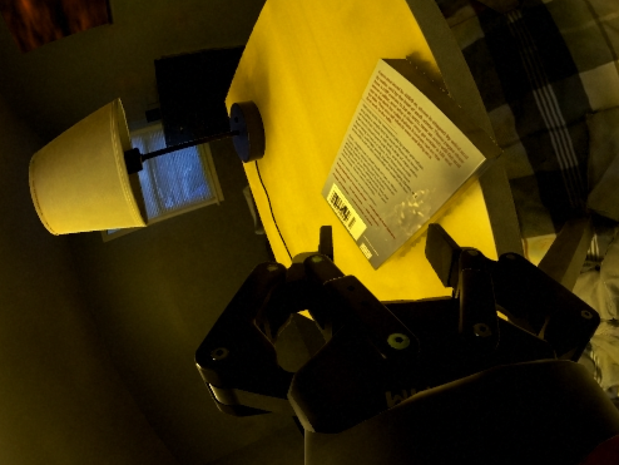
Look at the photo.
Hey, which is nearer the camera, the book located at (x=421, y=167) or the spot at (x=511, y=90)?

Looks like the book located at (x=421, y=167).

Depth-wise, the spot at (x=539, y=213) or the spot at (x=336, y=63): which comes first?

The spot at (x=336, y=63), I think.

From the camera's point of view, is the spot at (x=486, y=222) or the spot at (x=320, y=184) farther away?

The spot at (x=320, y=184), I'd say.

From the camera, how far is the table lamp located at (x=84, y=184)? Report lengths in cm.

It's roughly 32 cm from the lens.

Checking: how far is the spot at (x=602, y=167) from my camera right now? Report lengths in cm.

Approximately 29 cm.

How far is the spot at (x=112, y=197) from me, looking through this camera? Report lengths in cm.

34 cm, roughly.

